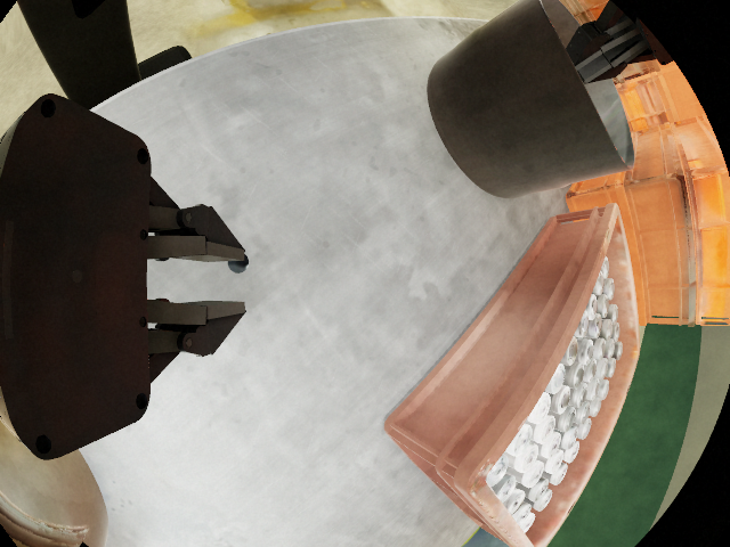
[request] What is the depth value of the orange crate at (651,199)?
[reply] Approx. 12.8 inches.
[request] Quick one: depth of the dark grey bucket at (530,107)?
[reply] Approx. 8.1 inches.
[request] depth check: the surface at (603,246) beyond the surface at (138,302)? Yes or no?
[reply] Yes.
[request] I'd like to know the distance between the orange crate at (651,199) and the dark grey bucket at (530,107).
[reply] Approx. 13.4 inches.
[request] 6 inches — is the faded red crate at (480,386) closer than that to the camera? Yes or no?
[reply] No.
